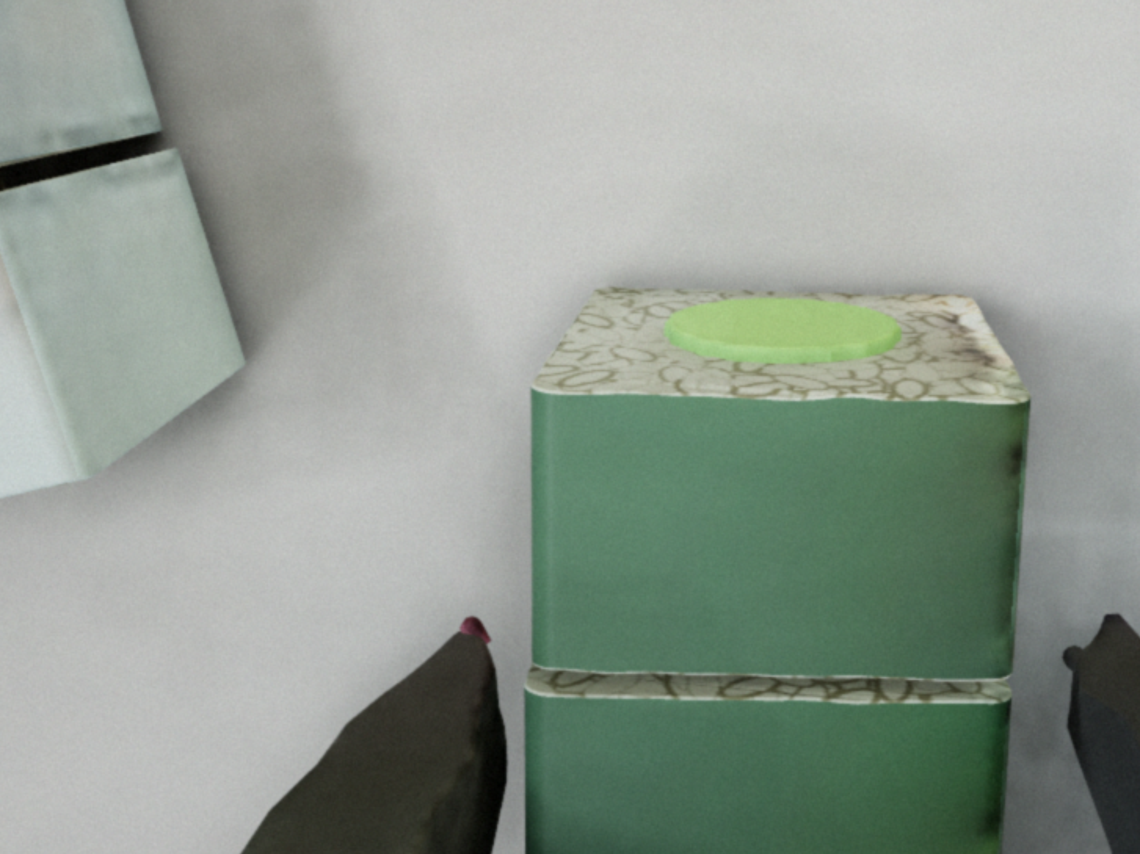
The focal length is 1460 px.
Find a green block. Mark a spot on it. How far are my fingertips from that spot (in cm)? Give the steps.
Where the fingertips would meet: at (780, 644), depth ≈ 12.6 cm
Green block: at (664, 411), depth ≈ 10.1 cm
Forward = object depth − fingertip depth = 10.1 − 12.6 = -2.5 cm
Right of the fingertips ≈ -0.9 cm
Down from the fingertips ≈ -2.2 cm
Total distance = √(forward² + right² + down²) = √((-2.5)² + (-0.9)² + (-2.2)²) = 3.4 cm
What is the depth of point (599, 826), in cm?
10.8
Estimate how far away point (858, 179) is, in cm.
13.5
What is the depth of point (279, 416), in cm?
13.9
